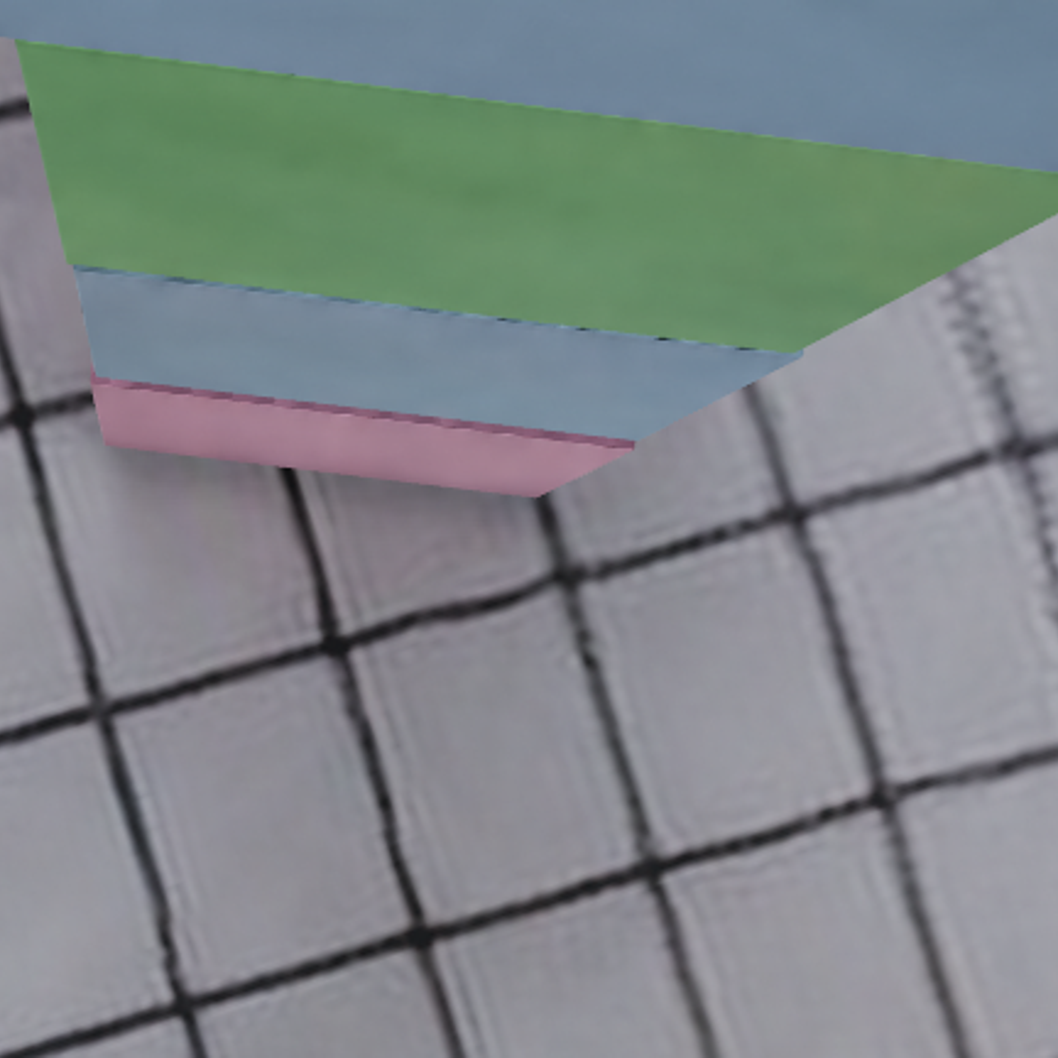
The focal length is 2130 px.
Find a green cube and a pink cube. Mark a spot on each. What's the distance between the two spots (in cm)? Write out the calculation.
Green cube: at (853, 231), depth ≈ 15.5 cm
Pink cube: at (287, 427), depth ≈ 29.1 cm
Gap in the image plane ≈ 4.0 cm
Depth gap = 29.1 − 15.5 = 13.6 cm
Total distance = √(gap in the image plane² + depth gap²) = √(4.0² + 13.6²) = 14.2 cm
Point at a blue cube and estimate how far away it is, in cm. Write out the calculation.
Position in the image: (140, 344)
Edge pixels: (83, 320), (722, 396)
Size in the image = √((722 − 83)² + (396 − 320)²) = 644 px
Real size ≈ 7.0 cm
Distance = focal length × real size / size in the image = 2130 × 7.0 / 644 = 23.2 cm
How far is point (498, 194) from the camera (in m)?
0.16
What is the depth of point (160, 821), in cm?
33.8
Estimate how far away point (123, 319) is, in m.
0.23
